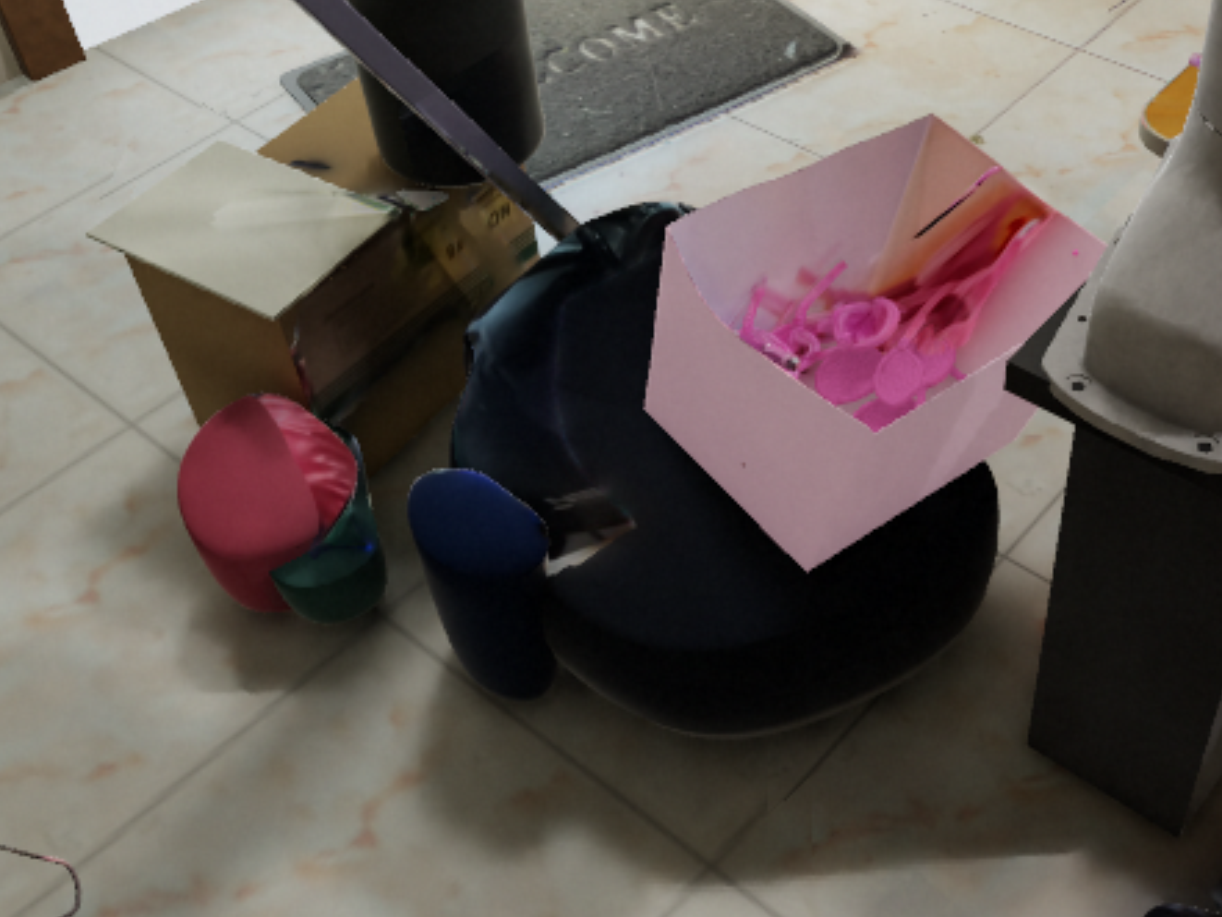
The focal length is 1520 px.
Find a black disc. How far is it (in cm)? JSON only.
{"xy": [730, 669], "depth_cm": 116.3}
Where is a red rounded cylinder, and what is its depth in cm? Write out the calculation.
Location: (261, 447)
Opposite edges: (210, 576), (307, 412)
Apparent size = √((307 − 210)² + (576 − 412)²) = 191 px
True size ≈ 16.6 cm
Distance = focal length × true size / apparent size = 1520 × 16.6 / 191 = 132.1 cm
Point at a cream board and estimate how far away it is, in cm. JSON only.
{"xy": [220, 236], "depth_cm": 139.2}
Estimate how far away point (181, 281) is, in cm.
137.1
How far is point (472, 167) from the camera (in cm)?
141.8
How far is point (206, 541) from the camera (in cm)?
131.3
